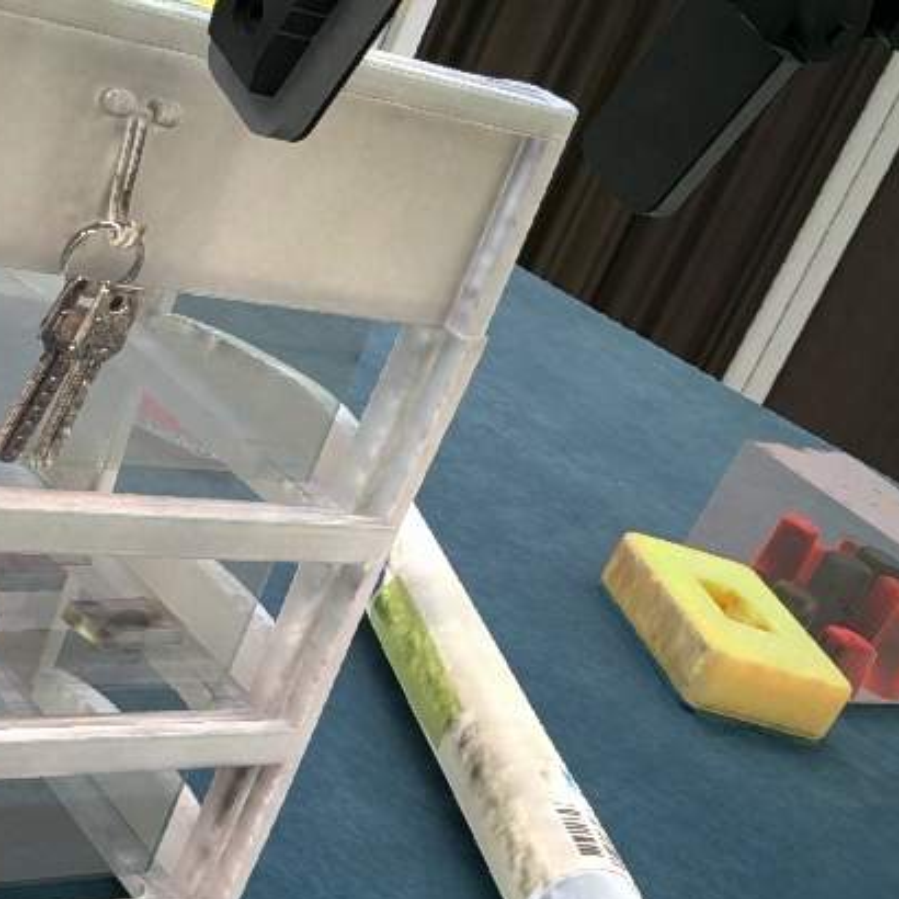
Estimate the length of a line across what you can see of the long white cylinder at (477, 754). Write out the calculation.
True size ≈ 3.6 cm
Endpoints: (444, 771), (540, 723)
Apparent size = sqrt((540 - 444)^2 + (771 - 723)^2) = 107 px
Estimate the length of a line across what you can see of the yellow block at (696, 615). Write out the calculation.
True size ≈ 12.5 cm
Endpoints: (625, 533), (810, 747)
Apparent size = sqrt((810 - 625)^2 + (747 - 533)^2) = 283 px
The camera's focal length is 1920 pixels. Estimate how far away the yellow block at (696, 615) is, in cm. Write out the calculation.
Distance = focal length * true size / apparent size = 1920 * 12.5 / 283 = 84.8 cm
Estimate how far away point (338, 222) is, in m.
0.429
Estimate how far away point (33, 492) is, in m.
0.428
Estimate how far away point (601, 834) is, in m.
0.591
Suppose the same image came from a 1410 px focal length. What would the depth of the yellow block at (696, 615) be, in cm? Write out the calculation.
Distance = focal length * true size / apparent size = 1410 * 12.5 / 283 = 62.3 cm
